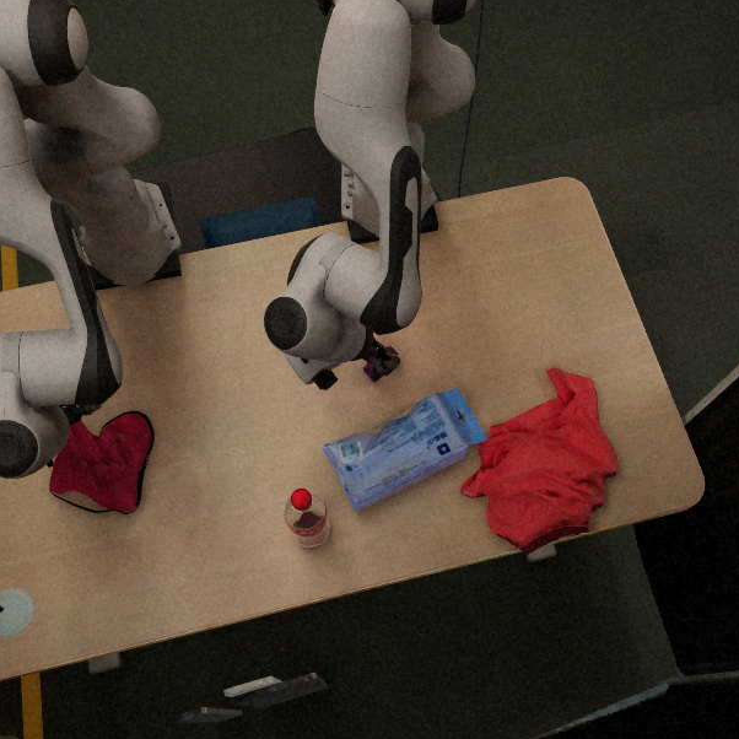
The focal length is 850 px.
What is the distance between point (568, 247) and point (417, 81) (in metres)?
0.528

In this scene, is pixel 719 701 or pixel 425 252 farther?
pixel 425 252

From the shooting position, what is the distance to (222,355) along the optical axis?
5.080 ft

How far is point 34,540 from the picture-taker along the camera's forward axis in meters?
1.417

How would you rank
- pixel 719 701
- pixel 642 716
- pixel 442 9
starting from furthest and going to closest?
pixel 642 716
pixel 719 701
pixel 442 9

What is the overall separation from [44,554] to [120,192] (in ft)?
2.010

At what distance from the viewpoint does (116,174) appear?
1397 millimetres

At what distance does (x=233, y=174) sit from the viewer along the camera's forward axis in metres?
2.278

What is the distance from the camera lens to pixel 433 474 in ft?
4.809

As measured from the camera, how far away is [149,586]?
139.0cm

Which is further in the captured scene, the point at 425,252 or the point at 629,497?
the point at 425,252

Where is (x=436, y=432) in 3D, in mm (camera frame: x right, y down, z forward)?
(112, 106, 1420)

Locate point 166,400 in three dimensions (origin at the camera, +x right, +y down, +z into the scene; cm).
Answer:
(-36.3, 5.6, 151.4)

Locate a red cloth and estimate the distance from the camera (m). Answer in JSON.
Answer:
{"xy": [544, 478], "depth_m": 1.395}

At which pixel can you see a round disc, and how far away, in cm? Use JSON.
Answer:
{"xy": [19, 607], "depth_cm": 137.4}

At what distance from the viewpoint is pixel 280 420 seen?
150.1cm

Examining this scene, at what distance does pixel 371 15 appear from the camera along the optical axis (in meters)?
0.939

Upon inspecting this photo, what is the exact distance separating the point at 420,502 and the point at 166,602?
44.9cm

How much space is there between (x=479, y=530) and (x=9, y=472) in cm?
76.1
